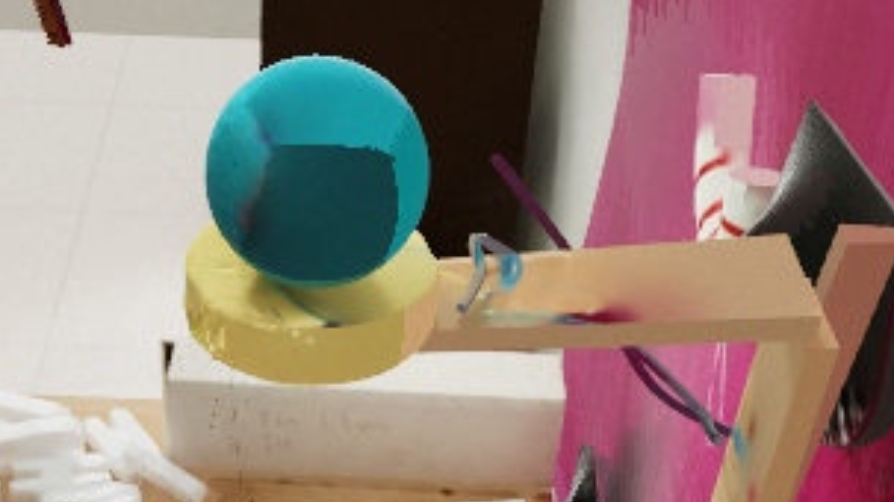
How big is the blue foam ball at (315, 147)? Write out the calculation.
Real span ≈ 8.4 cm
Edges: (315, 56), (315, 289)
Apparent span = 289 - 56 = 233 px
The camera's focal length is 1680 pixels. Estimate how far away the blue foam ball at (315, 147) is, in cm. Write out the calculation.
Depth = focal length * real span / apparent span = 1680 * 8.4 / 233 = 60.6 cm
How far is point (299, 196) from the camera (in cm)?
58.6
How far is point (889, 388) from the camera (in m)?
0.764
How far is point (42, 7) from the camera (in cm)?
102.3
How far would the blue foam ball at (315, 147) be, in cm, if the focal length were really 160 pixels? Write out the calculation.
Depth = focal length * real span / apparent span = 160 * 8.4 / 233 = 5.8 cm
